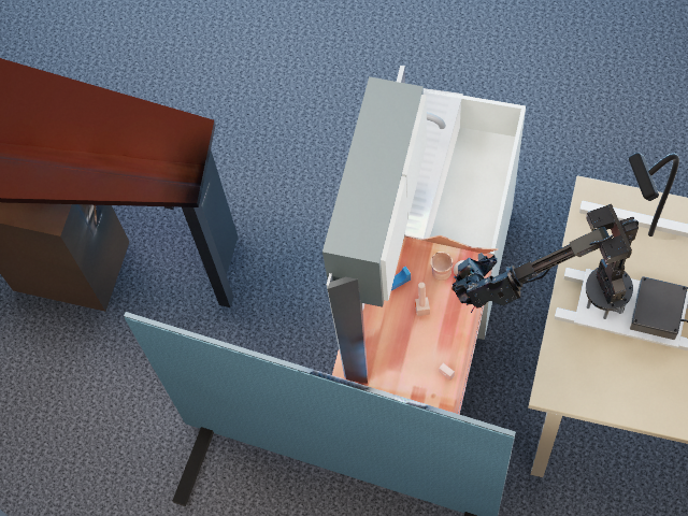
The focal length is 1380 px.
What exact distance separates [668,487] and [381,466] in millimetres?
692

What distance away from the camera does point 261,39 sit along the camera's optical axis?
3753 mm

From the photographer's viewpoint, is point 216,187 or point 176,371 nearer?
point 176,371

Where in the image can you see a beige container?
(445, 264)

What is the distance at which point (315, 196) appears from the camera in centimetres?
355.8

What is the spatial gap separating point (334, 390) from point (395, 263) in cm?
35.7

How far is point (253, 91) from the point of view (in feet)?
12.105

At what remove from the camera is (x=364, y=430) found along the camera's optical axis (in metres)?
2.834

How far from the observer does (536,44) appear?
369.8 centimetres

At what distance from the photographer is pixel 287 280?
11.386 feet

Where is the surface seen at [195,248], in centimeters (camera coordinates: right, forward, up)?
(-38.0, 351.8, 2.3)

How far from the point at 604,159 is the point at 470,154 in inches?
22.47

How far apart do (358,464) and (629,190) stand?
0.864 m

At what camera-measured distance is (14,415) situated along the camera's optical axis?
3370mm

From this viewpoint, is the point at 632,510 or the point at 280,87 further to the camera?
the point at 280,87

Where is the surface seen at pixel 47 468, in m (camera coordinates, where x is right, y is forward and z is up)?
(-0.712, 3.314, -0.505)

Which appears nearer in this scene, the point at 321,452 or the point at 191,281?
the point at 321,452

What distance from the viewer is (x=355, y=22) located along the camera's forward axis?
3.757 meters
